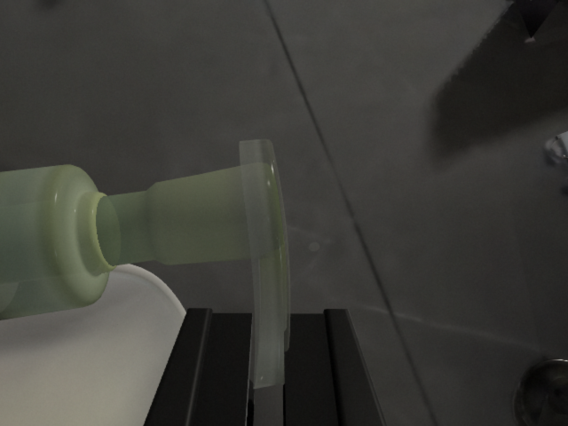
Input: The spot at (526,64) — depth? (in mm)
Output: 490
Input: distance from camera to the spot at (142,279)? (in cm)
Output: 37.4
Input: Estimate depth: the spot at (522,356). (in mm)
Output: 452
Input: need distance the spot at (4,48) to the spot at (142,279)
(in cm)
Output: 40.2
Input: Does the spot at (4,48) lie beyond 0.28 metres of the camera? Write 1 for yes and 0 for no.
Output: 1
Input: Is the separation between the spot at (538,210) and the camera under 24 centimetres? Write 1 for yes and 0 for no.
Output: 0
